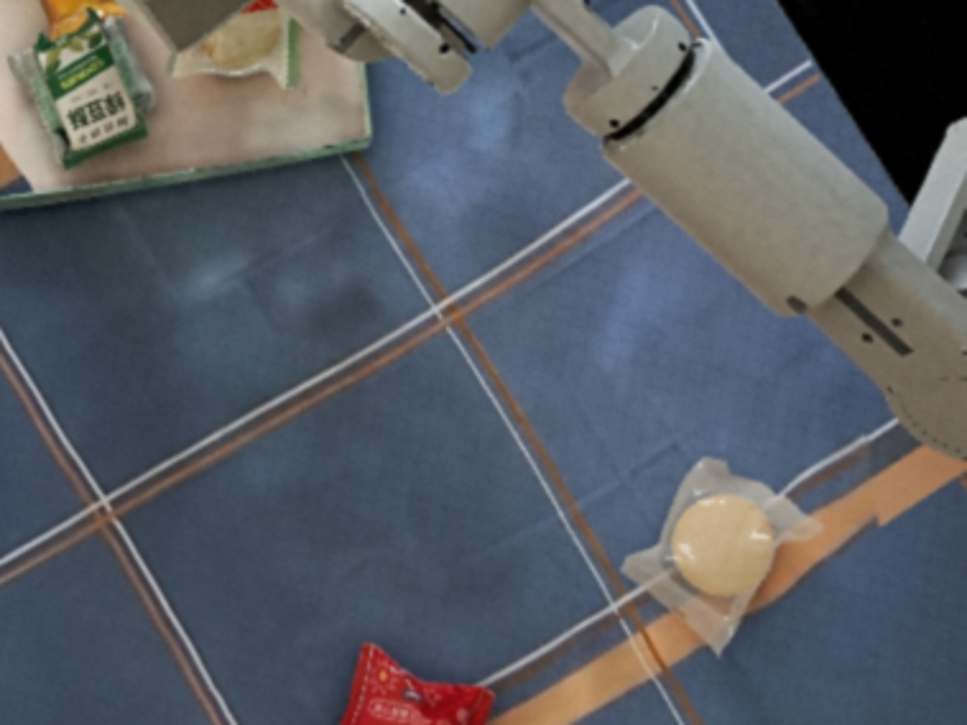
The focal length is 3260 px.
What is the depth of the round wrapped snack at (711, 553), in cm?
188.4
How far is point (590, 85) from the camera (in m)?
1.489
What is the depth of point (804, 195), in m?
1.490
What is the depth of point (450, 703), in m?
1.845
